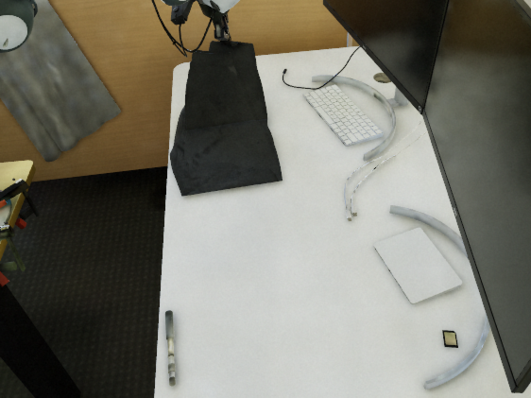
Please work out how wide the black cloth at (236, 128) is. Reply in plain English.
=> 25.2cm, roughly.
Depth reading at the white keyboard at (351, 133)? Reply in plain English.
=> Somewhere near 131.7cm.
